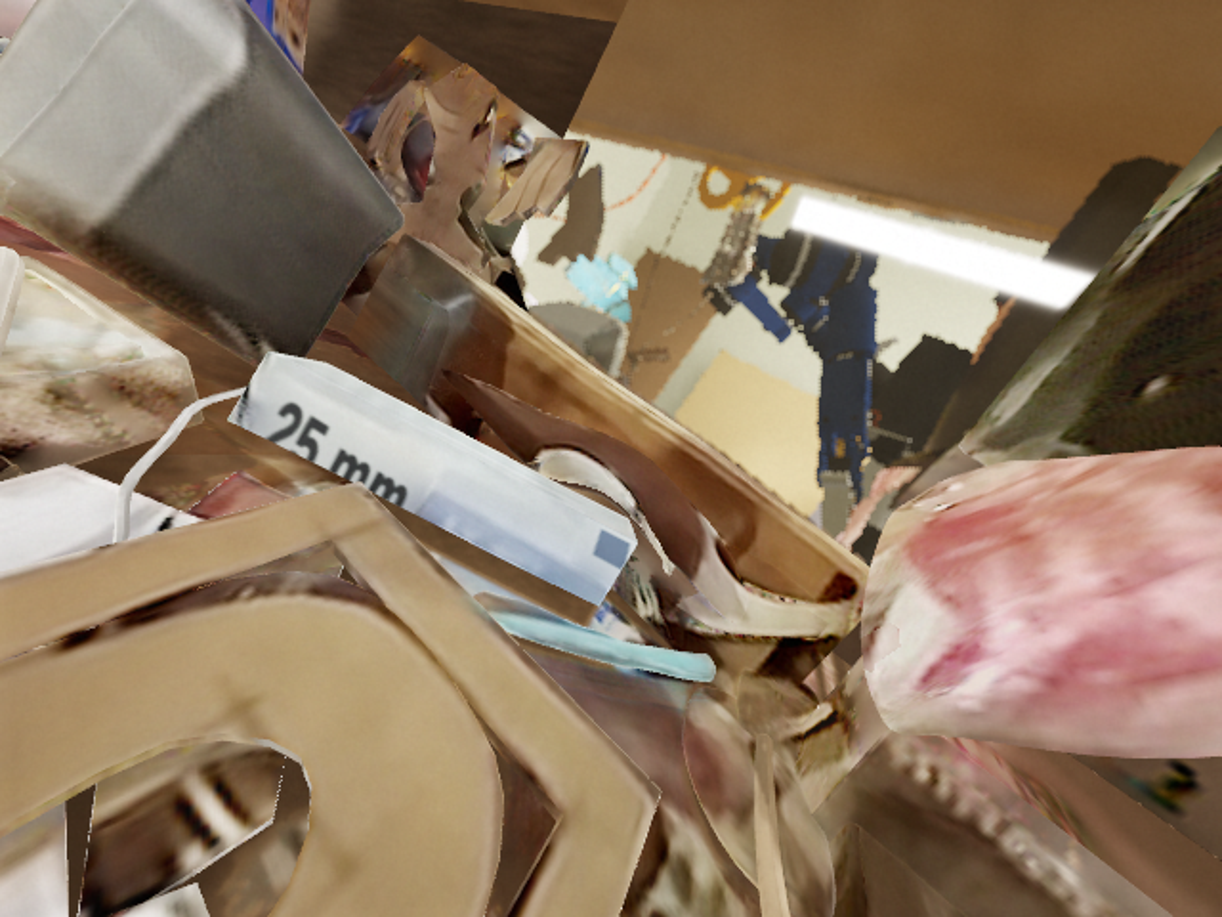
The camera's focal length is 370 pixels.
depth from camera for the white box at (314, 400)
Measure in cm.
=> In this image, the depth of the white box at (314, 400) is roughly 10.7 cm.
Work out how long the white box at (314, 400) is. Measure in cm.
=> The physical length of the white box at (314, 400) comes to roughly 12.2 cm.
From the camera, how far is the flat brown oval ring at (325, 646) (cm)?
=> The flat brown oval ring at (325, 646) sits 7.1 cm from the camera.
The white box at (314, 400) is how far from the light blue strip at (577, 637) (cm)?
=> The real-world distance between the light blue strip at (577, 637) and the white box at (314, 400) is approximately 10.5 cm.
